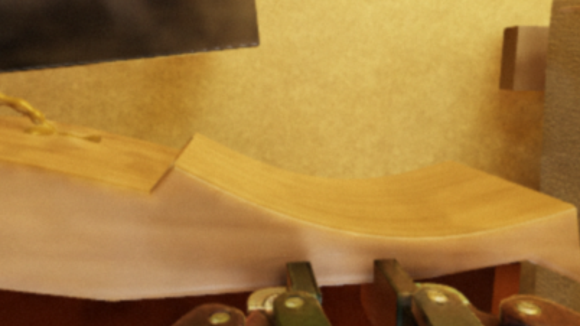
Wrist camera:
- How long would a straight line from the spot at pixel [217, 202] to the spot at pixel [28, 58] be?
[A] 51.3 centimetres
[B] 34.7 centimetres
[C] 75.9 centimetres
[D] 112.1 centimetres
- B
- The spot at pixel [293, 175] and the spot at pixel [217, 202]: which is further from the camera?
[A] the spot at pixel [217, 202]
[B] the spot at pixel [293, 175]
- B
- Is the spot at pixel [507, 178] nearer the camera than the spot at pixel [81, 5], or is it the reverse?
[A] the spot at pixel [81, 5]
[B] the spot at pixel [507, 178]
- A
